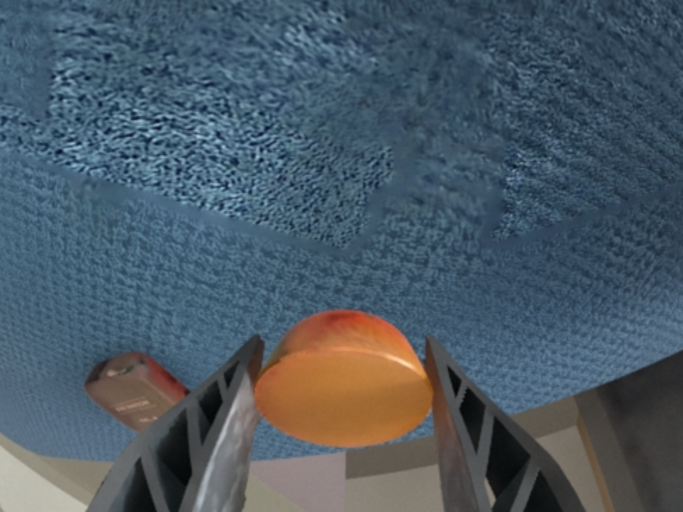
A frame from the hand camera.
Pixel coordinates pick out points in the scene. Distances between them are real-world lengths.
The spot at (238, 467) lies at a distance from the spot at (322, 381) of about 1.0 inches.
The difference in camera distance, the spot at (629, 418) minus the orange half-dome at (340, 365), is 5.5 inches.
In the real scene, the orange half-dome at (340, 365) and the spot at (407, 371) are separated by 0.5 inches, point to point.
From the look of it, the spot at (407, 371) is 3.0 inches from the camera.
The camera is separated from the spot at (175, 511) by 2.1 inches.
